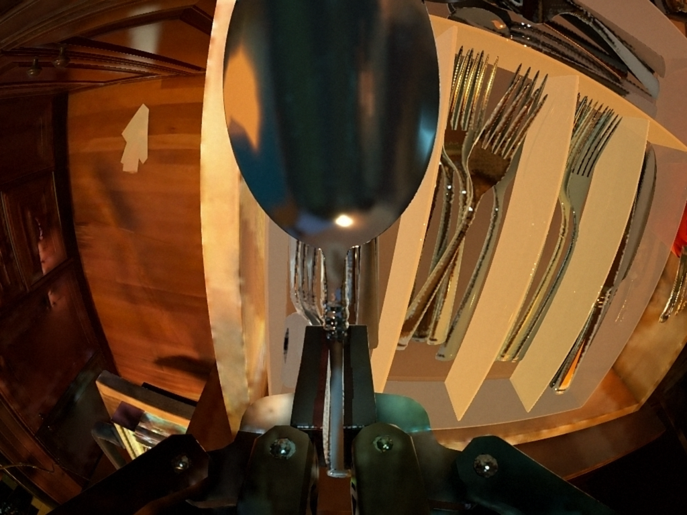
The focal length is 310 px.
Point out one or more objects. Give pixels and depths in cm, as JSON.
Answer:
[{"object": "kitchen cabinet", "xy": [53, 347], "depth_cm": 79.1}, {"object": "dinner fork", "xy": [554, 260], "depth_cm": 17.9}]

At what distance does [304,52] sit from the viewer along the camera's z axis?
0.157ft

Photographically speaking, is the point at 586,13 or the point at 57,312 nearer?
the point at 586,13

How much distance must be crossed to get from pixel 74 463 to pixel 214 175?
1675 mm

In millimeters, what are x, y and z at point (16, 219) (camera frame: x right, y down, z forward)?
(-1112, -129, 607)

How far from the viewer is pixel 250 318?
6.10 inches

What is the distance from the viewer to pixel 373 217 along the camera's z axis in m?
0.07

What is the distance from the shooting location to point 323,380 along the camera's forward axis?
0.223 ft

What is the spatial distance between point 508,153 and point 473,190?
31mm

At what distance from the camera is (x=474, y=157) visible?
0.501ft

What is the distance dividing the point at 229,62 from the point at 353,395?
2.86 inches

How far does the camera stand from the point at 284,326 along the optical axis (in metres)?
0.21

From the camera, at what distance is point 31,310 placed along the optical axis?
0.69 m

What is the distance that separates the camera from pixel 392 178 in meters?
0.07

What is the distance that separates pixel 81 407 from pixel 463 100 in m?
1.67

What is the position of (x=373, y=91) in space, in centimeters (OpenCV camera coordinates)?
(0.6, -3.2, 5.4)

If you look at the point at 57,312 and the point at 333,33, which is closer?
the point at 333,33

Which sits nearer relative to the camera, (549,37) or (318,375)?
(318,375)
